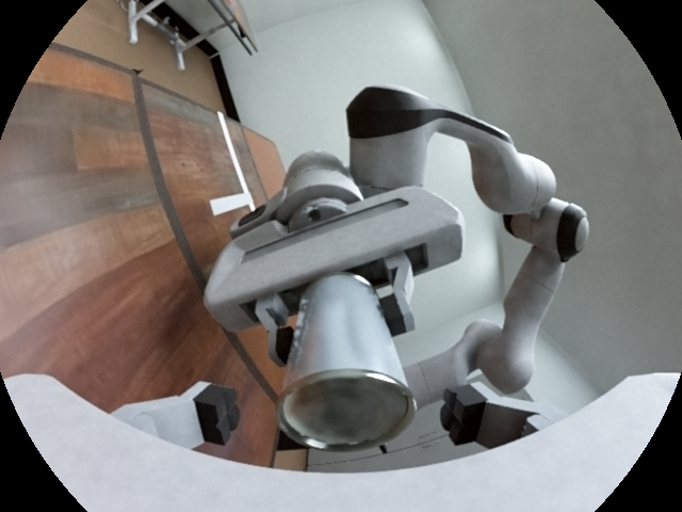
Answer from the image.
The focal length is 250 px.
Centering the tool tip on pixel (117, 339) calls for a sideways translation of 19 cm left.
To bring the jaws onto pixel (425, 223) vertically in the wrist view, the gripper should travel 8 cm up.
Pixel (117, 339) lies at roughly 14 cm from the camera.
